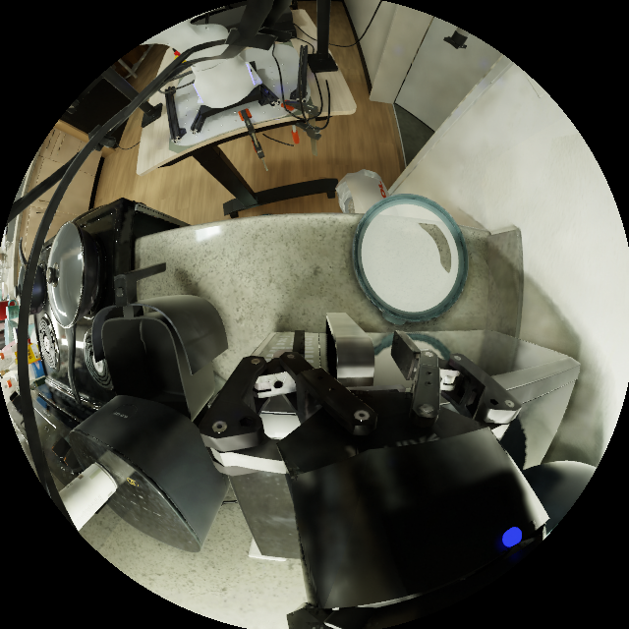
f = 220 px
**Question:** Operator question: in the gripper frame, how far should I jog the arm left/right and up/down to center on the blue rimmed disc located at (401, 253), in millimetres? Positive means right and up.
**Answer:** [150, 58]

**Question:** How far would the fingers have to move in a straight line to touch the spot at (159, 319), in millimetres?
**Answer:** 281

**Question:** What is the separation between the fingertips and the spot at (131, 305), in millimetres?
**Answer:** 328

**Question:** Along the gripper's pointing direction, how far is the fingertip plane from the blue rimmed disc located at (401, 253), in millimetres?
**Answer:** 259

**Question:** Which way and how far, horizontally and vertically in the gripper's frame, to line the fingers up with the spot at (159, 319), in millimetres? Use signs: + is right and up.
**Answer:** [-257, -24]

